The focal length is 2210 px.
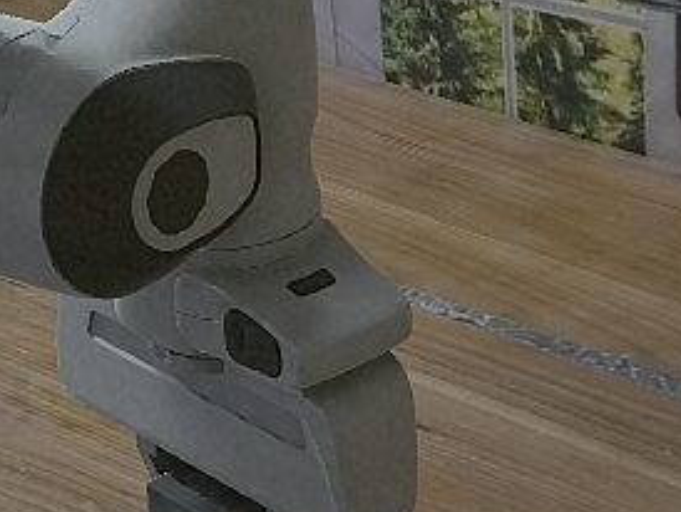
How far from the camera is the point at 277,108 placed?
86.0 cm

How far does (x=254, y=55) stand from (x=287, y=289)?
0.096m

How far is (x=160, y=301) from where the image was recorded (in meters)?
0.892

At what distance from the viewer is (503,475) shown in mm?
1147

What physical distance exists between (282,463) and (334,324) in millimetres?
74

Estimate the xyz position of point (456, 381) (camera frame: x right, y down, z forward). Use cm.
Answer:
(6.5, 7.0, 123.9)

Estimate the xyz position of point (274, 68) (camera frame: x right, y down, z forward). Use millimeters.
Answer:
(-25, -72, 854)

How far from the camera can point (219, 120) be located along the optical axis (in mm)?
809

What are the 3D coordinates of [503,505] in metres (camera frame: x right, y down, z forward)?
(0.083, 0.127, 1.121)

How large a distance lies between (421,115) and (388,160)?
0.277ft

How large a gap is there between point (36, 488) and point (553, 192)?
470 millimetres

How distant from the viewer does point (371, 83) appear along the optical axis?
165.5cm

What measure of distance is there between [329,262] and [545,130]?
692 mm

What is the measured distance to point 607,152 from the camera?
1529 mm

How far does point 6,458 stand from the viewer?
1.173 meters

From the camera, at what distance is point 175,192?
2.624 feet

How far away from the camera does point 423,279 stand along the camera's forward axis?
53.38 inches
